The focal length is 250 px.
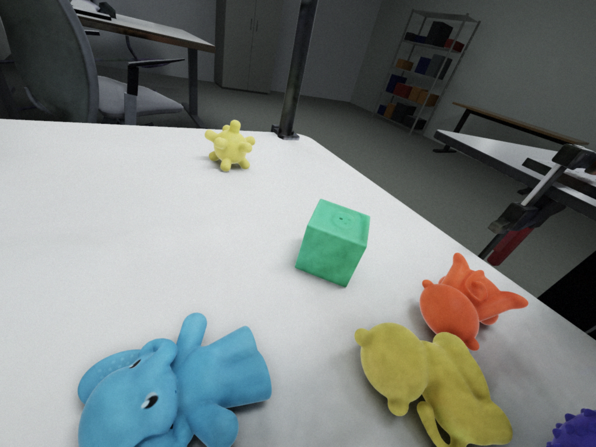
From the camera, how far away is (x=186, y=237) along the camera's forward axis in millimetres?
247

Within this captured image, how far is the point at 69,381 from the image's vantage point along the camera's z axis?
13.9 cm

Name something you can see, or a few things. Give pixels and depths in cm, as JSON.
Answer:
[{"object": "yellow knobby toy", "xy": [234, 150], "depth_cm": 36.3}, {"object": "orange toy", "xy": [457, 311], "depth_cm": 20.0}, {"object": "green block", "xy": [331, 256], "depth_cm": 22.6}, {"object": "light blue toy", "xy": [182, 390], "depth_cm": 12.7}, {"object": "chair", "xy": [45, 49], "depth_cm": 106.4}]

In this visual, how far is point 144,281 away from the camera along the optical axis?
19.9cm

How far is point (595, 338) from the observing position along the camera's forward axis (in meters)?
0.419

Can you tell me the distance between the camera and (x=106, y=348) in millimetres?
156

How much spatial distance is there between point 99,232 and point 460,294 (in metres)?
0.321

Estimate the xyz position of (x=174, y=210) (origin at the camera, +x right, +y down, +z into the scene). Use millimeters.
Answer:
(-135, -15, 276)

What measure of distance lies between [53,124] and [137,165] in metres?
0.166

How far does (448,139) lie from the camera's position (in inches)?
17.25

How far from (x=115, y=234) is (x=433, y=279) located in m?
0.326

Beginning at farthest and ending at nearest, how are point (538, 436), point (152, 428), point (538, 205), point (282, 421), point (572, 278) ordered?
point (572, 278) → point (538, 205) → point (538, 436) → point (282, 421) → point (152, 428)

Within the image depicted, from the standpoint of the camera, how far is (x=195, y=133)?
463 millimetres

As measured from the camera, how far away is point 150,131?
427mm

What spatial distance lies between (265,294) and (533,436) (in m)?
0.211

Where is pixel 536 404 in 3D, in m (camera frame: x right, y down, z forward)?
(0.179, 0.137, 0.190)

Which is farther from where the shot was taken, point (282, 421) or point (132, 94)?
point (132, 94)

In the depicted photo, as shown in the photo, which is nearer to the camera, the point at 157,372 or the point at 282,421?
the point at 157,372
